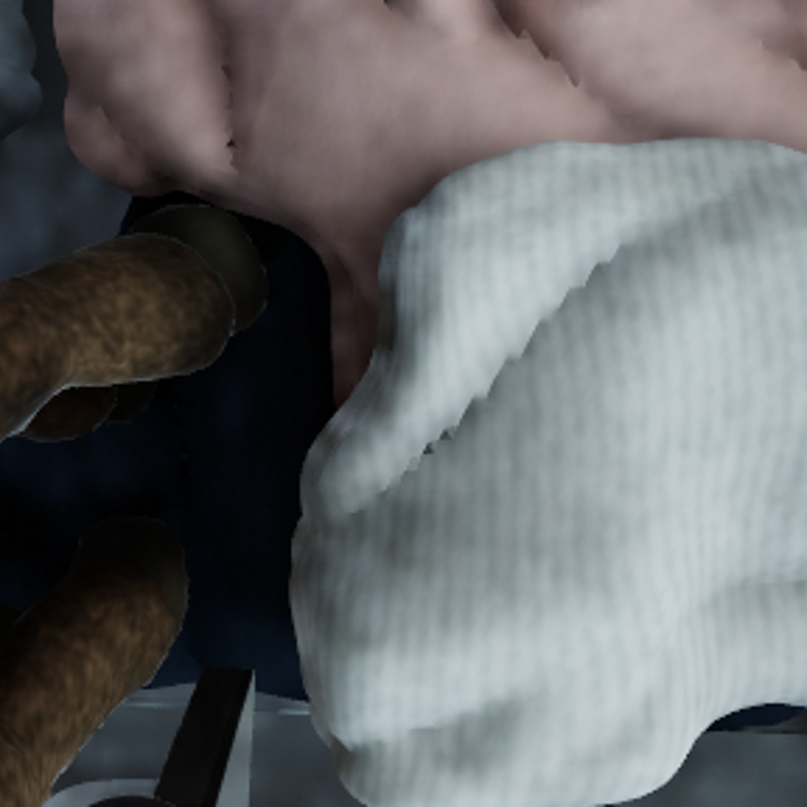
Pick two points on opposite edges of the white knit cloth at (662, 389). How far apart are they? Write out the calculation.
Actual size ~ 12.3 cm
Opposite edges: (662, 140), (662, 783)
Size in the image = 783 - 140 = 643 px
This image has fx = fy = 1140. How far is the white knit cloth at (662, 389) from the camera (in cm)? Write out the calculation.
Depth = focal length * actual size / size in the image = 1140 * 12.3 / 643 = 21.8 cm
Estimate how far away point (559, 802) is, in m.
0.203
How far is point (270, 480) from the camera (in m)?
0.266
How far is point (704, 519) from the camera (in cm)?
22.1
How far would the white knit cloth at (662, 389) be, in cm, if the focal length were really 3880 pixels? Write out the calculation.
Depth = focal length * actual size / size in the image = 3880 * 12.3 / 643 = 74.2 cm
